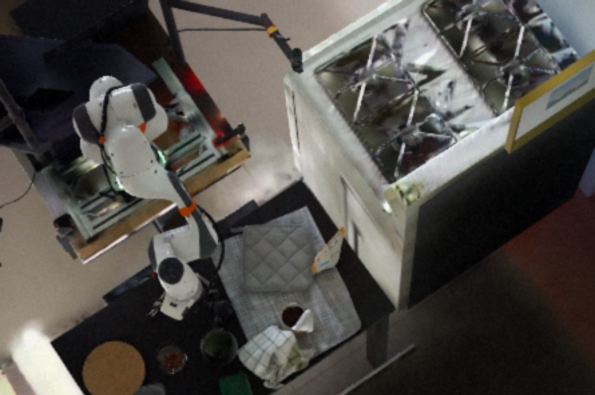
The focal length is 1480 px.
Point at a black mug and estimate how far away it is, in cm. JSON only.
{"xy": [217, 351], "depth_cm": 437.2}
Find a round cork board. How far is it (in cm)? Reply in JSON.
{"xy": [126, 372], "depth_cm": 435.4}
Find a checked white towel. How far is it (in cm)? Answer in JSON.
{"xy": [265, 360], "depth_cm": 431.4}
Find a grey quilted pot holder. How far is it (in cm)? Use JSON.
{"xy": [273, 247], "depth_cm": 445.9}
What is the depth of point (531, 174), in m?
4.558
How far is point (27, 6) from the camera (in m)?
4.710
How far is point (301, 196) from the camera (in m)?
4.516
